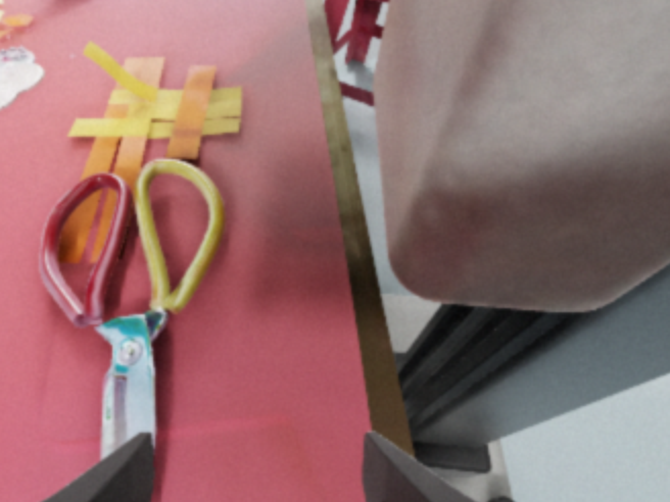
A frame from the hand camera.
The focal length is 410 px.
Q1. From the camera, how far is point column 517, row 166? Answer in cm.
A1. 11.8

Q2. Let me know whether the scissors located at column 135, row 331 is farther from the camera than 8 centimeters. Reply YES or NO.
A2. YES

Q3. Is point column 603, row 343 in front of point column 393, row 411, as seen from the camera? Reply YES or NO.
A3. NO

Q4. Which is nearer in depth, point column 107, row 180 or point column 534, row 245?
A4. point column 534, row 245

